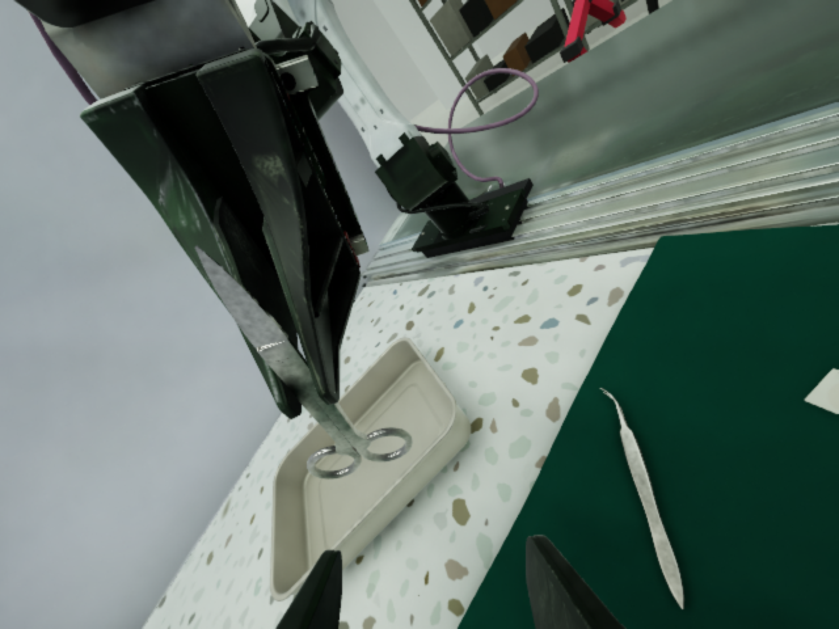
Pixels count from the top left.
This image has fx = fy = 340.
Work out how the tool tip must move in its own frame to touch the silver scissors seen at (x=266, y=329). Give it in inches.
Answer: 2.1 inches left, 2.4 inches up, 1.0 inches forward
State the up/down offset of the surface at (x=428, y=210) from the gripper's pointing line in the gripper frame. Give it in inches.
Answer: 9.3 inches up
What's the approach distance from the fingertips to the surface at (x=813, y=518), in inches?
Answer: 3.0 inches
how far do the fingers have to go forward to get to the silver tweezers seen at (x=649, y=505)
Give it in inches.
Answer: 4.5 inches
What is the Euclidean distance from the gripper fingertips to the surface at (x=357, y=577), in inches?
Answer: 11.1 inches
